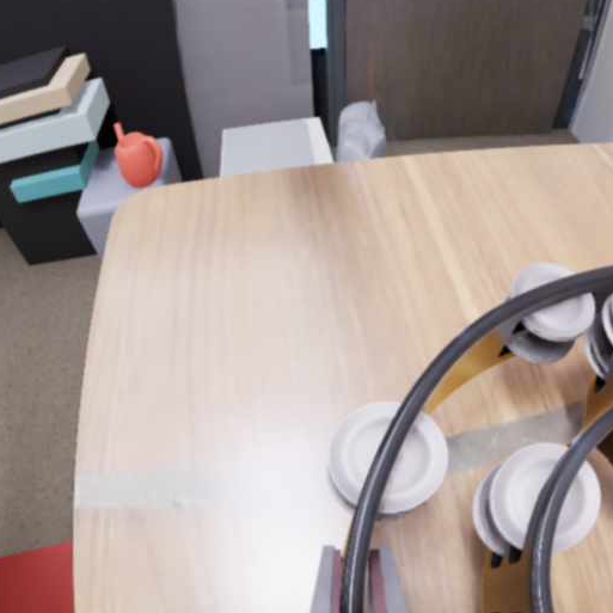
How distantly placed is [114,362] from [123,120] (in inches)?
52.22

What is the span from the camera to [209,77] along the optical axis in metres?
1.294

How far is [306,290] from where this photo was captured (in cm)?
26.7

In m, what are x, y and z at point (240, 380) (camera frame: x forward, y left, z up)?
(0.237, 0.034, -0.038)

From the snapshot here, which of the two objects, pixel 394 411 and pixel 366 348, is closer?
pixel 394 411

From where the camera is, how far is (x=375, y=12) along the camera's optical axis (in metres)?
1.281

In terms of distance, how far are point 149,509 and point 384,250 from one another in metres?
0.194

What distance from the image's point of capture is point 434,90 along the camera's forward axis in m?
1.535

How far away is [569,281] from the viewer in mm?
157

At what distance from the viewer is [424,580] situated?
175 mm

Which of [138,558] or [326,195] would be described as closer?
[138,558]

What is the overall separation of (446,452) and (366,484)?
0.028 m

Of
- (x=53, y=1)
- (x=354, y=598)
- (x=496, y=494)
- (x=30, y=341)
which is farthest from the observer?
(x=30, y=341)

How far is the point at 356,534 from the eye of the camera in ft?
0.369

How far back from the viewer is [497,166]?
0.319 metres

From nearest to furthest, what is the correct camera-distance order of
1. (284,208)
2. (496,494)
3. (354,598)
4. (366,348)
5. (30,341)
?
1. (354,598)
2. (496,494)
3. (366,348)
4. (284,208)
5. (30,341)

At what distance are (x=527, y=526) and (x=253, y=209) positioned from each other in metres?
0.250

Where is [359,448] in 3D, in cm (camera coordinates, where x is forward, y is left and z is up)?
(13.7, -1.5, -4.3)

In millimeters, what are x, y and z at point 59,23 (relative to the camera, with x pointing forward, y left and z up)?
(1025, 716, 758)

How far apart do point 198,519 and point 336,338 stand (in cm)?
11.5

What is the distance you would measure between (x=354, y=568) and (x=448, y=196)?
0.841ft

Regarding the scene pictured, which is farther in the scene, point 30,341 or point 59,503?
point 30,341

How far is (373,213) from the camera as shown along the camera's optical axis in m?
0.299
